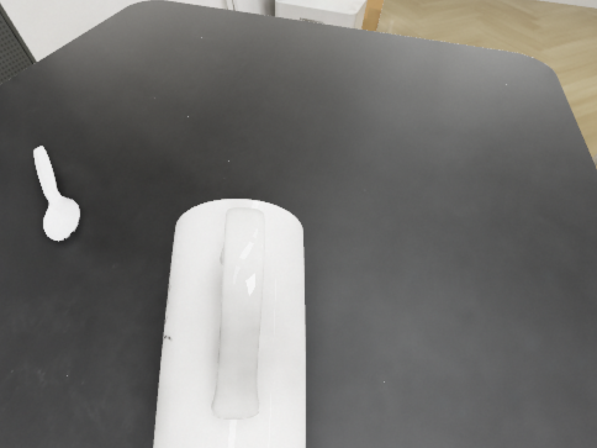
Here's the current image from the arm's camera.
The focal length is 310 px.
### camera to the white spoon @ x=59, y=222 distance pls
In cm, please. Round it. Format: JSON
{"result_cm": 25}

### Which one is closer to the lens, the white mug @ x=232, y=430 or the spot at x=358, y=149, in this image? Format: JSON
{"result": "white mug @ x=232, y=430"}

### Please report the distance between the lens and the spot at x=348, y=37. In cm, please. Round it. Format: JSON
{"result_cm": 48}

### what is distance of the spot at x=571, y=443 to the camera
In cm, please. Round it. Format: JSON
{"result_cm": 19}

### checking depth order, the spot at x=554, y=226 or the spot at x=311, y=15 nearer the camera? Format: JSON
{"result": "spot at x=554, y=226"}

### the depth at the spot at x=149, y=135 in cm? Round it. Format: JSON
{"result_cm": 32}

